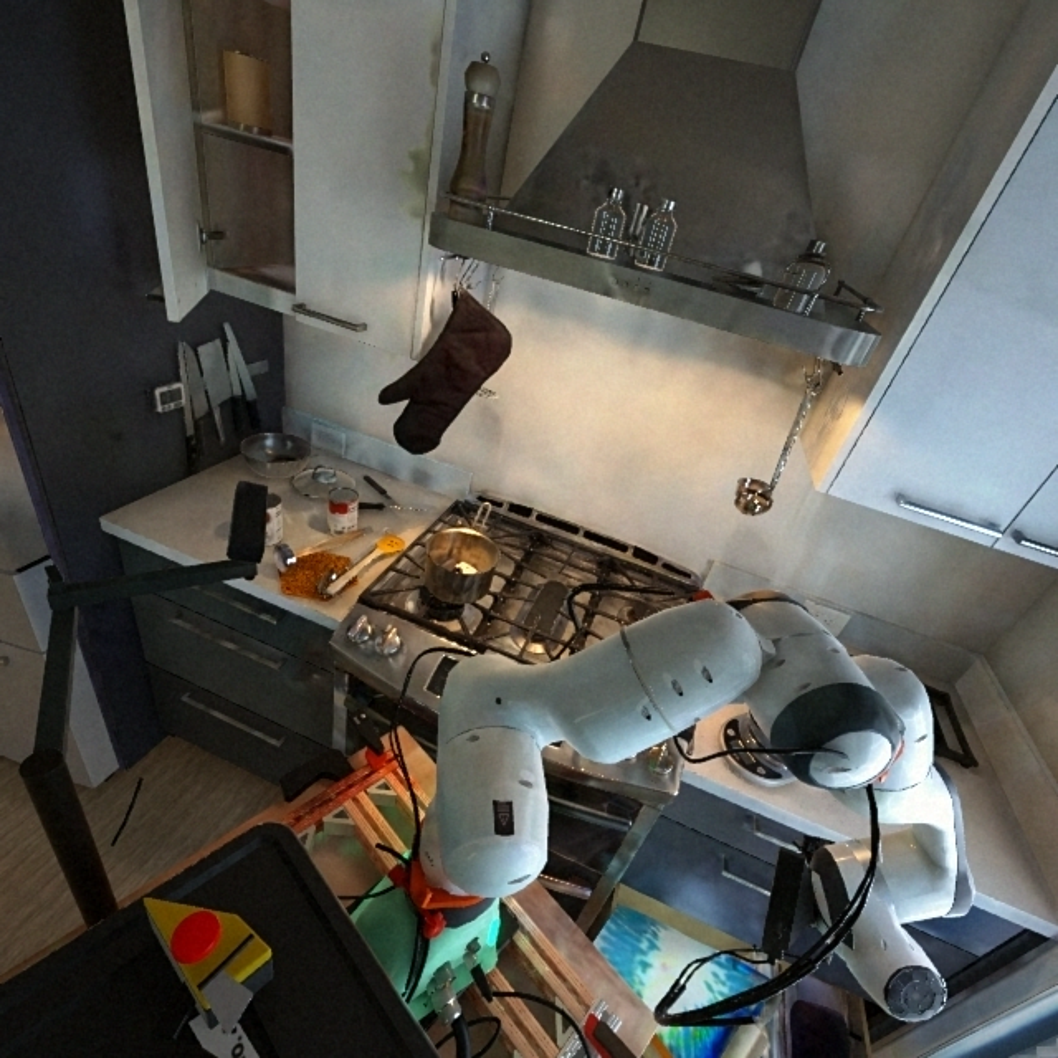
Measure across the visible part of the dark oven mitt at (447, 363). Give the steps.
Physical size ≈ 35.2 cm
Opposite edges: (393, 432), (489, 312)
Size in the image = √((489 − 393)² + (432 − 312)²) = 154 px
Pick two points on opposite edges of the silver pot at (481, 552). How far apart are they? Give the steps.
Physical size ≈ 17.7 cm
Opposite edges: (426, 552), (500, 552)
Size in the image = 500 − 426 = 74 px
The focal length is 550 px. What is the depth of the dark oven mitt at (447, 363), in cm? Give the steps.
Depth = focal length × physical size ÷ size in the image = 550 × 35.2 ÷ 154 = 125.7 cm
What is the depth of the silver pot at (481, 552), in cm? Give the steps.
Depth = focal length × physical size ÷ size in the image = 550 × 17.7 ÷ 74 = 131.6 cm
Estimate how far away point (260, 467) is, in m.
1.56
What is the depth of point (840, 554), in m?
1.44
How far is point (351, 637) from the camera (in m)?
1.14
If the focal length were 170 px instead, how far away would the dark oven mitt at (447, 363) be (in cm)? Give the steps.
Depth = focal length × physical size ÷ size in the image = 170 × 35.2 ÷ 154 = 38.9 cm
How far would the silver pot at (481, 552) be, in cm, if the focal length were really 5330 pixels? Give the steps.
Depth = focal length × physical size ÷ size in the image = 5330 × 17.7 ÷ 74 = 1274.9 cm
